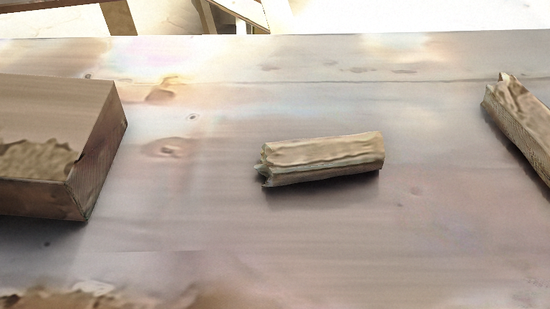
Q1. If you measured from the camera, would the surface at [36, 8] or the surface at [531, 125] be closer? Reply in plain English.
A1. The nearer one is the surface at [531, 125].

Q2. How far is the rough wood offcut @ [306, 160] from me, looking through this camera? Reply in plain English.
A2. That's 21.5 centimeters.

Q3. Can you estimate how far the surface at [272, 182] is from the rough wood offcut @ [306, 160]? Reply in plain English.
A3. I get 1.9 centimeters.

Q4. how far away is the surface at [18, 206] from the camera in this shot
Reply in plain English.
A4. Roughly 20.4 centimeters from the viewpoint.

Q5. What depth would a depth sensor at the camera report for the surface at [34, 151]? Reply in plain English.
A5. Depth: 19.5 centimeters.

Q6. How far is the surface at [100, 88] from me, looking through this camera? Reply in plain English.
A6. The surface at [100, 88] sits about 21.6 centimeters away.

